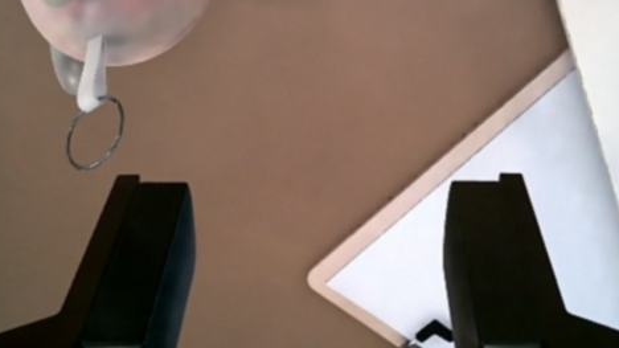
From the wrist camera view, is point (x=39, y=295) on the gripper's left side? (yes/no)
yes
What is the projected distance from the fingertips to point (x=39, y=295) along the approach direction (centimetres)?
17.7 centimetres
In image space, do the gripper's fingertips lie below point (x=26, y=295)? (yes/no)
no
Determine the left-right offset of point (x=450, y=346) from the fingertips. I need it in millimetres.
right: 60 millimetres
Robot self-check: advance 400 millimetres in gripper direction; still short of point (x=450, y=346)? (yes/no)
no
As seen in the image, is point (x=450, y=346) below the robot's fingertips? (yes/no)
yes
